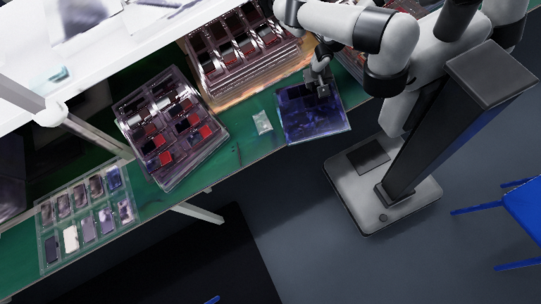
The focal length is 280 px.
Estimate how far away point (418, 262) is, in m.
1.50
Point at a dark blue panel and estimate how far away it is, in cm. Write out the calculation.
Position in the image: (300, 128)
Opposite edges: (281, 116), (340, 101)
Span in the image = √((340 − 281)² + (116 − 101)²) = 61 px
Actual span ≈ 24.7 cm
Distance = focal length × actual span / span in the image = 280 × 24.7 / 61 = 113.4 cm
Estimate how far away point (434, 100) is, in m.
0.69
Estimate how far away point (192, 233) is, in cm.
182.3
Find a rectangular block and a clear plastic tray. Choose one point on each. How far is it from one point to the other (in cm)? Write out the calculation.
Rectangular block: at (176, 110), depth ≈ 114.2 cm
Clear plastic tray: at (183, 85), depth ≈ 118.1 cm
Offset across the image ≈ 11.3 cm
Depth offset = 118.1 − 114.2 = 3.9 cm
Distance = √(offset across the image² + depth offset²) = √(11.3² + 3.9²) = 12.0 cm
